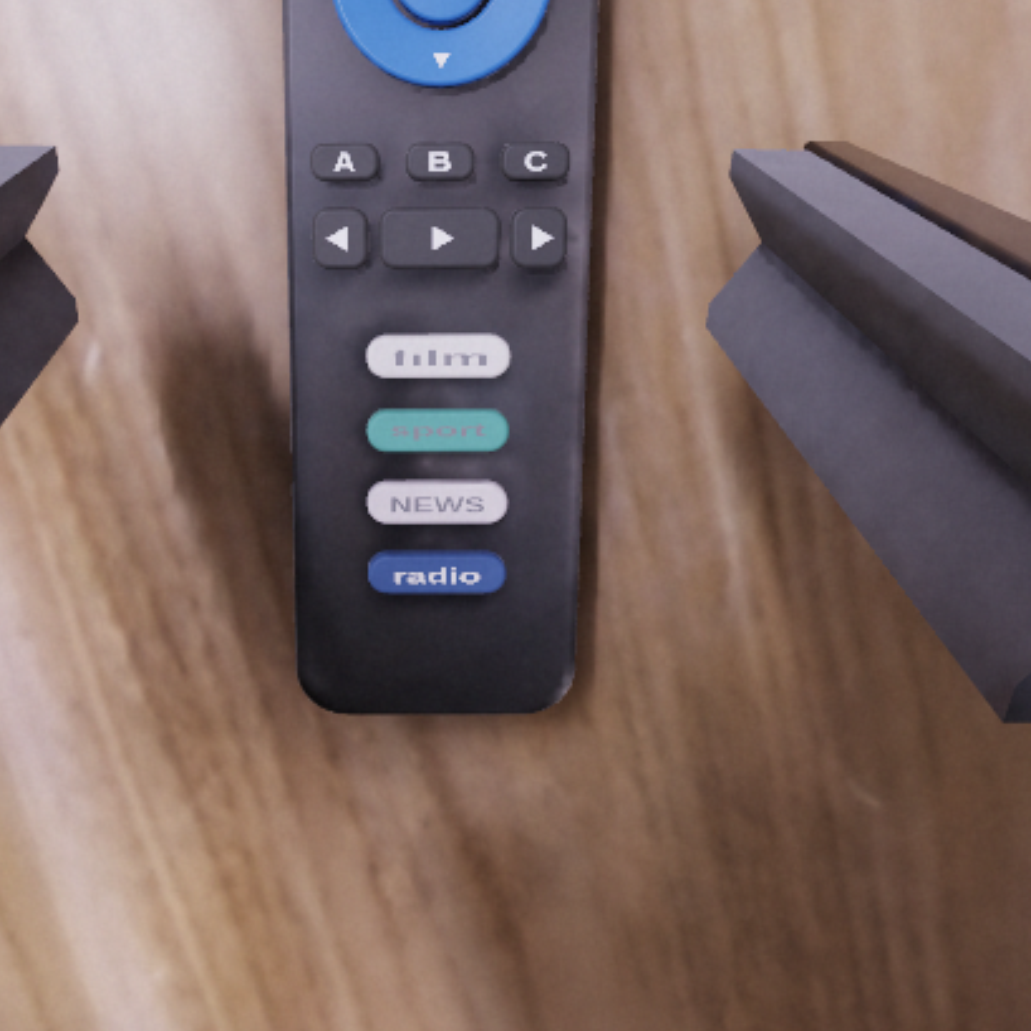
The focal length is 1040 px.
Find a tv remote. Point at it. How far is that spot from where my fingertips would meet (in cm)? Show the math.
Where the fingertips would meet: pixel (392, 211), depth ≈ 11.8 cm
Tv remote: pixel (472, 540), depth ≈ 13.7 cm
Forward = object depth − fingertip depth = 13.7 − 11.8 = 1.9 cm
Right of the fingertips ≈ 1.1 cm
Down from the fingertips ≈ 4.0 cm
Total distance = √(forward² + right² + down²) = √(1.9² + 1.1² + 4.0²) = 4.6 cm
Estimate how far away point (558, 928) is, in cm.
16.9
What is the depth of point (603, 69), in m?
0.143
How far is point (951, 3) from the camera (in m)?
0.141
